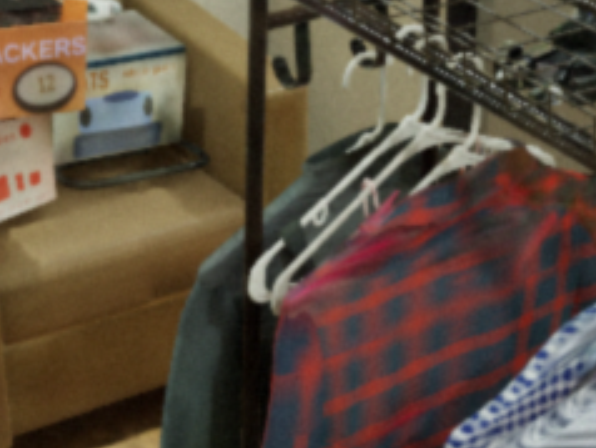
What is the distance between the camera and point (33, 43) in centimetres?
338.7

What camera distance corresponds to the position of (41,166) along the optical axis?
11.656 feet

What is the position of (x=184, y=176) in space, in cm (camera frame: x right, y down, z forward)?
(-22.6, -9.4, 377.9)

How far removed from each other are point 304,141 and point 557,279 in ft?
5.486

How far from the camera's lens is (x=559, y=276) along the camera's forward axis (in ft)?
6.489

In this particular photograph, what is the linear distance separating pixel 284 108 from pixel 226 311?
5.104 ft

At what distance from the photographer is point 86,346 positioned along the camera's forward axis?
359.4 centimetres

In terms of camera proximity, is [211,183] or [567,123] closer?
[567,123]

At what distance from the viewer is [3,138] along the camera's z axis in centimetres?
348.6

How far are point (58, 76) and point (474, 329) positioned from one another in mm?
1680

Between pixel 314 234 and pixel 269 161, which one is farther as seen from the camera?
pixel 269 161

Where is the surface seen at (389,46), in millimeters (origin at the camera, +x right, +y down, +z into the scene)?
(80, -156, 1670)

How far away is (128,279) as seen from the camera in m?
3.567

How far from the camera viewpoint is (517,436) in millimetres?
1538

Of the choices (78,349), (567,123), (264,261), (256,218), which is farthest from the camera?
(78,349)

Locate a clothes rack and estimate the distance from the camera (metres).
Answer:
[499, 101], 1.556 metres

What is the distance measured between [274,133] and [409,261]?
1765mm

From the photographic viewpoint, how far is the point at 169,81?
3.763 m
